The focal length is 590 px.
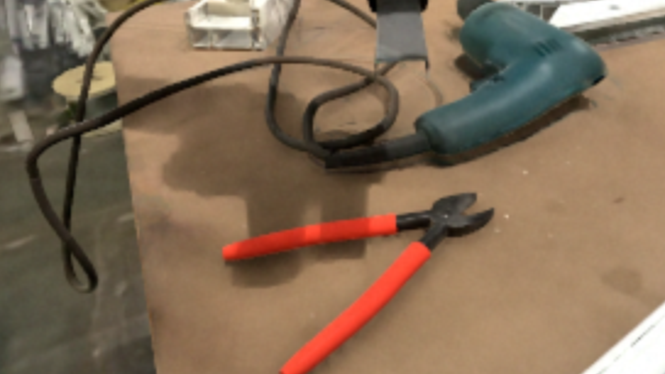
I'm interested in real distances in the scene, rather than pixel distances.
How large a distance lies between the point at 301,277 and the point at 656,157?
246 millimetres

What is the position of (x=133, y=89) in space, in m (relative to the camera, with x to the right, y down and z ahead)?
(-0.163, -0.089, 0.554)

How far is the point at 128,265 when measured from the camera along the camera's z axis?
1533 millimetres

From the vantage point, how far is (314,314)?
31.5cm

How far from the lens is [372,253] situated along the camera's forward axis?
13.49 inches

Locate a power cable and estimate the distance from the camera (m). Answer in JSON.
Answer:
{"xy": [91, 275], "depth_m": 0.580}

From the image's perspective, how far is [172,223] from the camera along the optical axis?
391 millimetres

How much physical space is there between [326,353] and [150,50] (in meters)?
0.435

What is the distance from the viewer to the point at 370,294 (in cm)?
30.4

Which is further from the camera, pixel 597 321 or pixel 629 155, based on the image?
pixel 629 155

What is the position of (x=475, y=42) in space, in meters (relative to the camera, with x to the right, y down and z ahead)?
(0.122, -0.123, 0.481)

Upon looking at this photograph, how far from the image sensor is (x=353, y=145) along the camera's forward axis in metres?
0.423

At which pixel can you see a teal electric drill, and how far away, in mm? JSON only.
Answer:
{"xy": [531, 67], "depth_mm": 408}

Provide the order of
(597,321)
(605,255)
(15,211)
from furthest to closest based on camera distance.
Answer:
(15,211)
(605,255)
(597,321)

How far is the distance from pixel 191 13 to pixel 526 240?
1.351 ft

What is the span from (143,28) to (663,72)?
53.9 cm

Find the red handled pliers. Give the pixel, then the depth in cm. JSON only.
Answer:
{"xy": [336, 333], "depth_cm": 29.0}

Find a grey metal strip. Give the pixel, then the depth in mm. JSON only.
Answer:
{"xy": [404, 25], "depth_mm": 293}

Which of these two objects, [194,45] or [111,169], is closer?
[194,45]

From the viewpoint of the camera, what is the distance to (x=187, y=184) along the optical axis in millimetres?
423

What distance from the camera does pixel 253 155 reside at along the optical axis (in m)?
0.442
